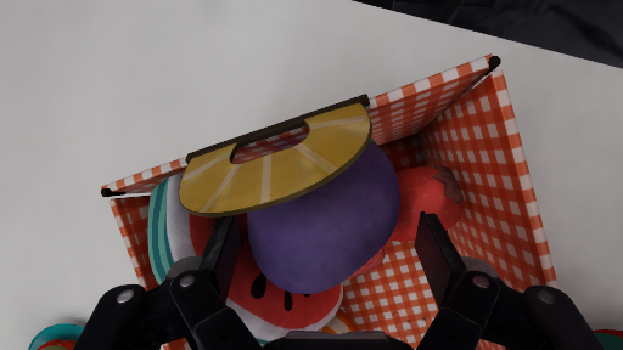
<question>what depth is the spot at pixel (573,284) at
Tell me briefly.</question>
<answer>It's roughly 21.5 cm from the lens.</answer>
<question>what depth is the spot at pixel (605,261) at
Tell me briefly.</question>
<answer>It's roughly 21.0 cm from the lens.</answer>
<question>what depth is the spot at pixel (170,49) at
Tell me briefly.</question>
<answer>It's roughly 24.2 cm from the lens.</answer>
<question>Please give the horizontal and the vertical move that line up the jaws with the spot at pixel (170,49). Tell me briefly.</question>
<answer>Slide 11.3 cm to the left and 5.9 cm up.</answer>
<question>What direction, left or right, puts the gripper in line with the spot at pixel (573,284)? Tell me briefly.</question>
<answer>Right for the spot at pixel (573,284).</answer>
